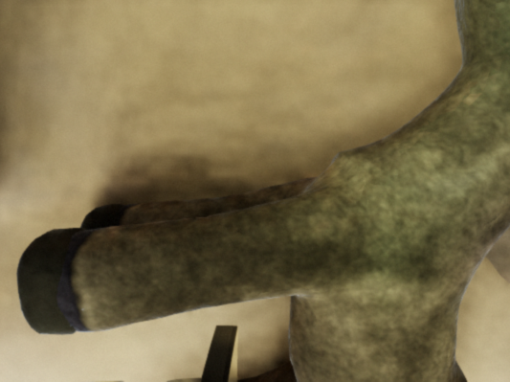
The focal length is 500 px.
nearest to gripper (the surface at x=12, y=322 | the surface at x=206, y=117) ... The surface at x=206, y=117.
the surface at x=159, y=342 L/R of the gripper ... Left.
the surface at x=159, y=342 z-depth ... 18.7cm.
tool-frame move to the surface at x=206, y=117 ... 5.7cm to the left, 7.3cm up, 2.1cm forward.
